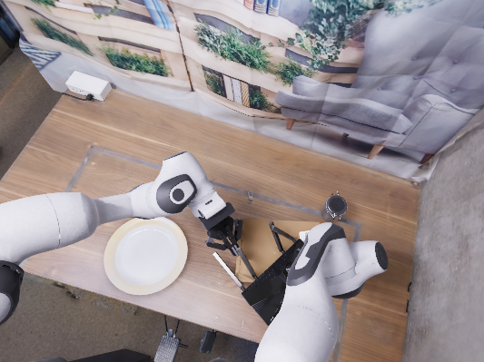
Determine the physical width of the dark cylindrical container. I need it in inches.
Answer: about 3.1 inches
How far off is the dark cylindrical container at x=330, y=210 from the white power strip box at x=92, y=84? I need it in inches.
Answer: about 40.6 inches
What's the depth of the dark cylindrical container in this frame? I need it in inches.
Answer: about 45.9 inches
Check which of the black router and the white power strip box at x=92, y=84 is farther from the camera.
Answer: the white power strip box
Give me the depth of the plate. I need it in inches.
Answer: about 42.8 inches
